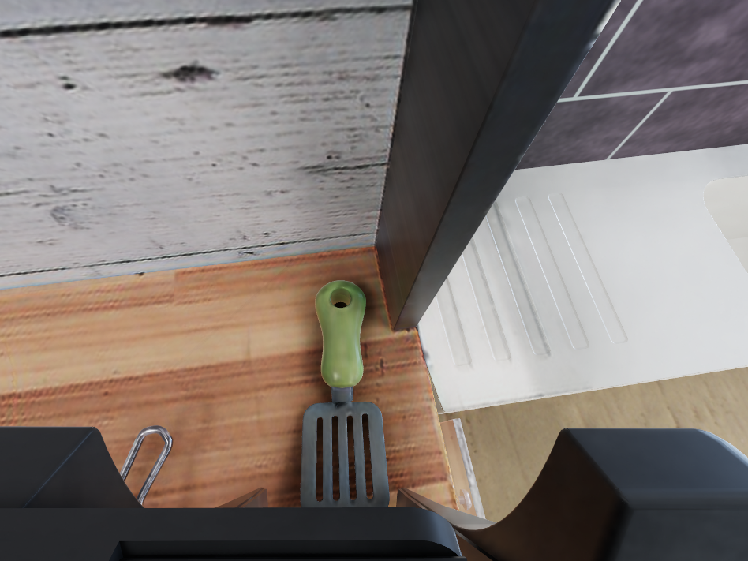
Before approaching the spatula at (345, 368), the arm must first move 5 millimeters to the right and 36 millimeters up.
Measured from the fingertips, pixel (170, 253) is 124 millimeters away.
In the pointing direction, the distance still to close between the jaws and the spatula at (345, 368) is 29 millimeters.
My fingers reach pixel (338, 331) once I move 2 millimeters to the right, 46 millimeters up and 40 millimeters forward.
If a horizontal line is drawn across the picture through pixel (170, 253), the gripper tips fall below it.
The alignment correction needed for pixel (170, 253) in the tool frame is 74 millimeters to the left and 73 millimeters up.
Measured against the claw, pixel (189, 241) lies left.
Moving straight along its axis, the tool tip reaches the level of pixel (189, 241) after 62 millimeters.
